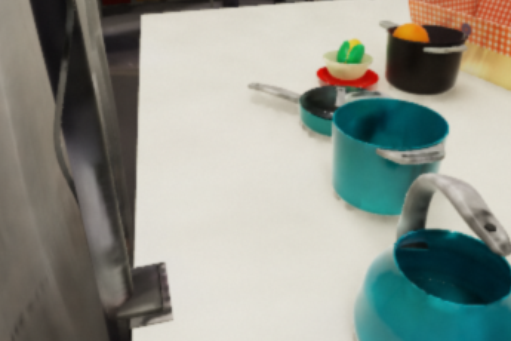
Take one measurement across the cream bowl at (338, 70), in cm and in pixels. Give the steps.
Physical span ≈ 6.7 cm
Edges: (326, 63), (368, 68)
Span in pixels = √((368 - 326)² + (68 - 63)²) = 42 px
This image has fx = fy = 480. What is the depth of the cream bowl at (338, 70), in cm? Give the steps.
Distance from the camera = focal length × physical span / span in pixels = 480 × 6.7 / 42 = 76.6 cm
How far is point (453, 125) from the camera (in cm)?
65.2
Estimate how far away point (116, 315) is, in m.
0.379
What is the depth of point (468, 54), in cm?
79.5
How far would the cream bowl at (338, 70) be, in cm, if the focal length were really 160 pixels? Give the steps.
Distance from the camera = focal length × physical span / span in pixels = 160 × 6.7 / 42 = 25.5 cm
